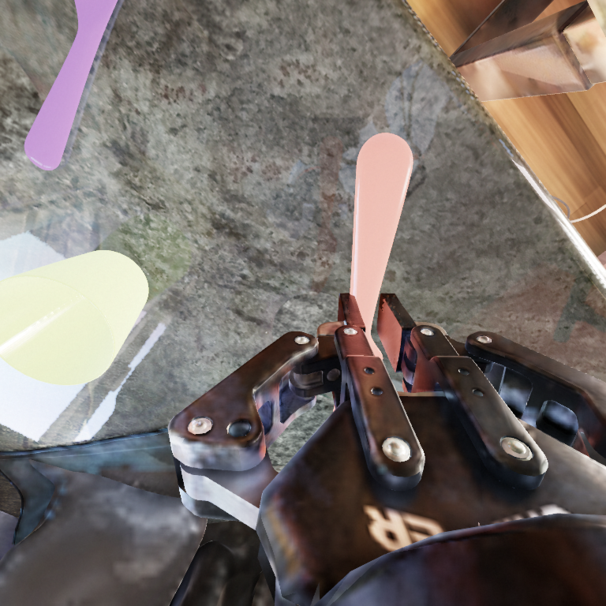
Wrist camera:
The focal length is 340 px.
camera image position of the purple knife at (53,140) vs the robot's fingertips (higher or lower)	higher
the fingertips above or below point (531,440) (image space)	above
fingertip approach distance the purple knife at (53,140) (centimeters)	10
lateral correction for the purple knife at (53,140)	left
